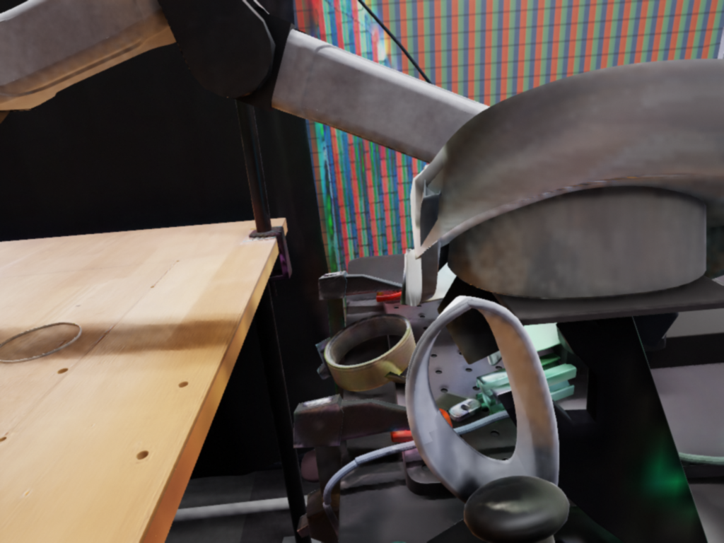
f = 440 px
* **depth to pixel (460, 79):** 106.2 centimeters.
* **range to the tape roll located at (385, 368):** 36.6 centimeters.
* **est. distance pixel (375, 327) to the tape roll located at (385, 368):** 7.8 centimeters.
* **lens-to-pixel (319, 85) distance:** 33.0 centimeters.
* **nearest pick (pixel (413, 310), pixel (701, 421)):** Pixel (701, 421).
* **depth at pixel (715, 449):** 28.0 centimeters.
